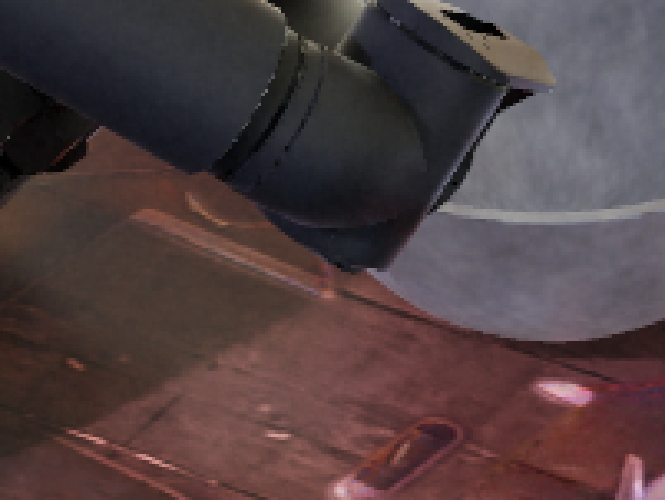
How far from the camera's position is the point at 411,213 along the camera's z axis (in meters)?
2.51

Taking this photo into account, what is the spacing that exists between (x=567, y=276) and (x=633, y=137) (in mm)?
245

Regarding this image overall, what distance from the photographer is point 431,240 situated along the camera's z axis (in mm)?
2798

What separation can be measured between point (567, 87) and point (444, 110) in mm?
554

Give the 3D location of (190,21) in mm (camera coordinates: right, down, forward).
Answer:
(-62, -100, 2413)

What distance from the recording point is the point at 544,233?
2.77m

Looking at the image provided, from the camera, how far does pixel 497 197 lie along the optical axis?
3016 millimetres

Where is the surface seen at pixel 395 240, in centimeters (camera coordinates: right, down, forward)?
(2.9, -0.5, 251.4)

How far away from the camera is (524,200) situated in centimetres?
301.5

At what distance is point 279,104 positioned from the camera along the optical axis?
2.43m

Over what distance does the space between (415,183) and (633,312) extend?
0.36 meters

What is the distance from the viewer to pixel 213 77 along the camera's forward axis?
241.7 centimetres

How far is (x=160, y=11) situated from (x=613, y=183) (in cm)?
65.3

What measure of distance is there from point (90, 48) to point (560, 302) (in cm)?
48.3

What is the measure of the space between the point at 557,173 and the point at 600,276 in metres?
0.24

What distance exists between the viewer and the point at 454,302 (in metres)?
2.84

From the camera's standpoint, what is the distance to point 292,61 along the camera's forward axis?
8.009 feet

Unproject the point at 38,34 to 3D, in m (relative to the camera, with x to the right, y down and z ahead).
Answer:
(-0.128, -0.094, 2.397)
